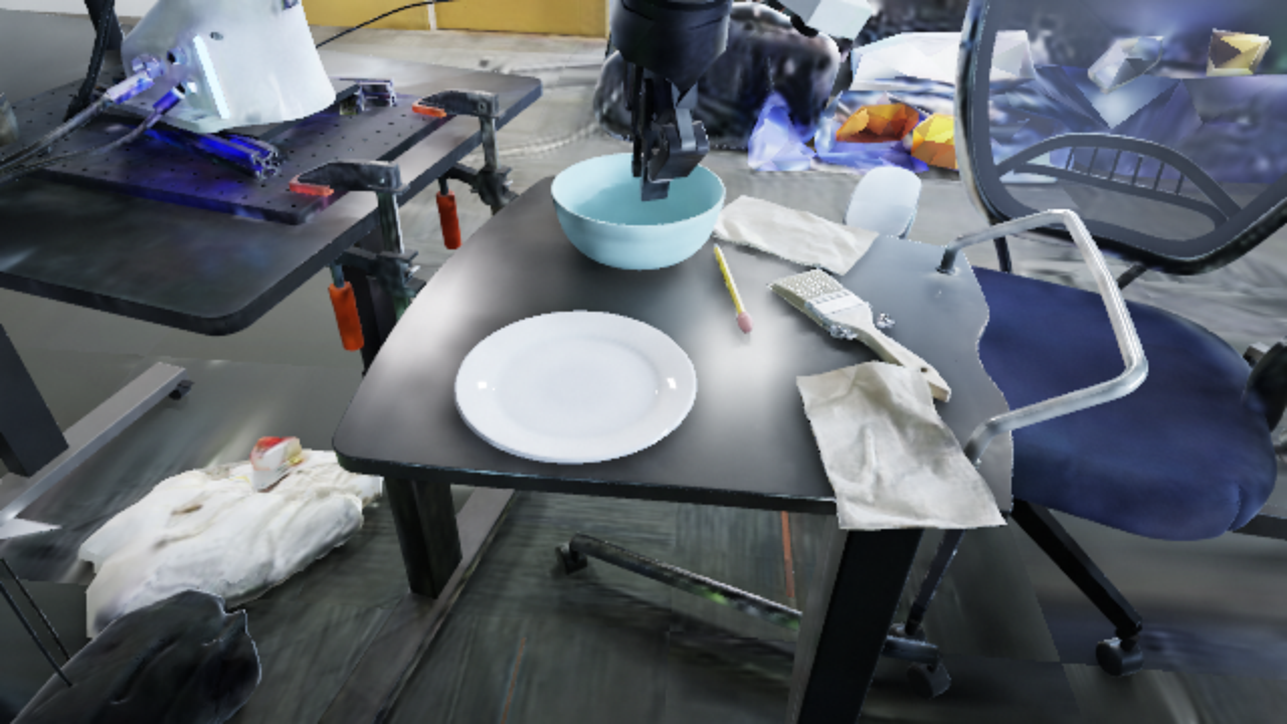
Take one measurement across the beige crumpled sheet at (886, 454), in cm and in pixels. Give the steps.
True size ≈ 10.0 cm
Edges: (826, 472), (955, 434)
Size in the image = sqrt((955 - 826)^2 + (472 - 434)^2) = 134 px
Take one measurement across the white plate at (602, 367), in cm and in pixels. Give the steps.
True size ≈ 18.7 cm
Edges: (454, 387), (695, 387)
Size in the image = 695 - 454 = 241 px
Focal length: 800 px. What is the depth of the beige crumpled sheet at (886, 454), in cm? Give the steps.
Distance from the camera = focal length * true size / size in the image = 800 * 10.0 / 134 = 59.7 cm
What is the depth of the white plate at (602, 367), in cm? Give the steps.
Distance from the camera = focal length * true size / size in the image = 800 * 18.7 / 241 = 62.1 cm
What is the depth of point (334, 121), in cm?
86.8
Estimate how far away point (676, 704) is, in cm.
117.1
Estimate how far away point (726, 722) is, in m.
1.151
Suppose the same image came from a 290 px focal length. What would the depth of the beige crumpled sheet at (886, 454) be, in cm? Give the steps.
Distance from the camera = focal length * true size / size in the image = 290 * 10.0 / 134 = 21.6 cm
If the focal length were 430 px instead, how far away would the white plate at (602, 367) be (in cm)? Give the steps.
Distance from the camera = focal length * true size / size in the image = 430 * 18.7 / 241 = 33.4 cm
